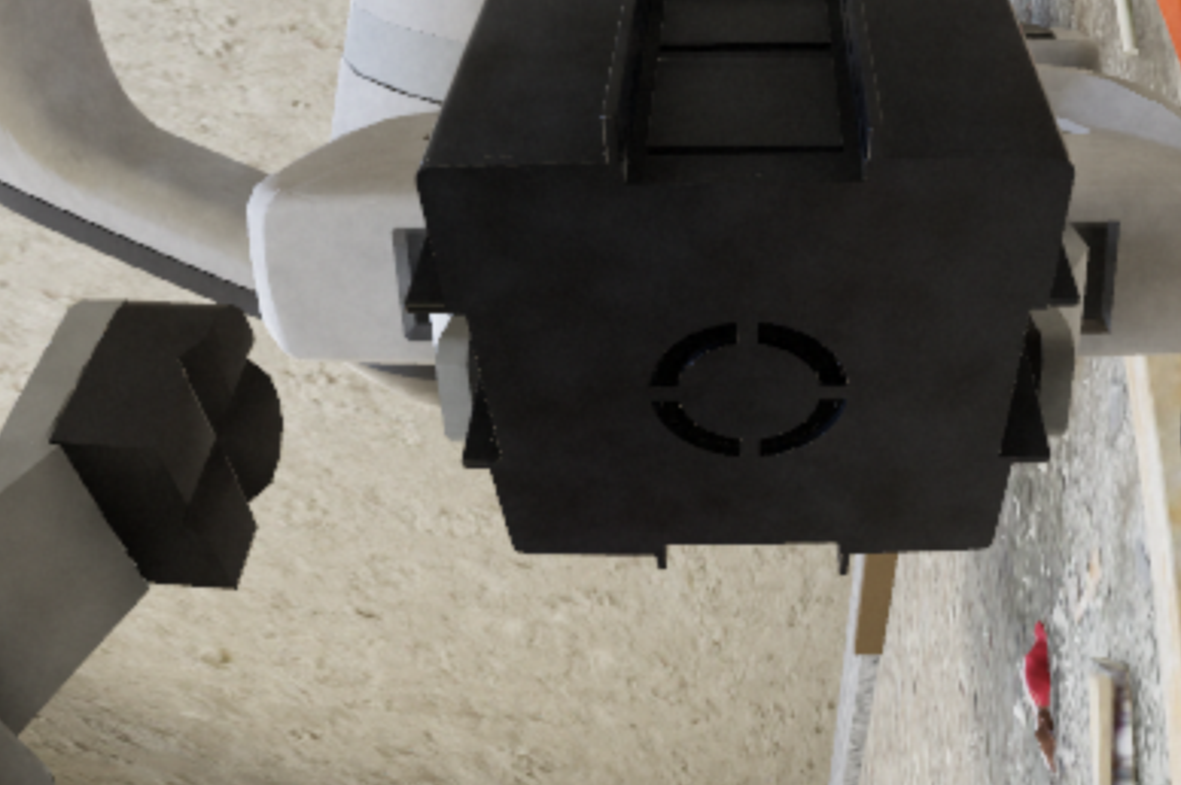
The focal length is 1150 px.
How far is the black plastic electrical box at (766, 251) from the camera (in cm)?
11.7
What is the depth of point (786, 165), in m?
0.111
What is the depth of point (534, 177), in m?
0.108
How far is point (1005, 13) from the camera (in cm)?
12.9
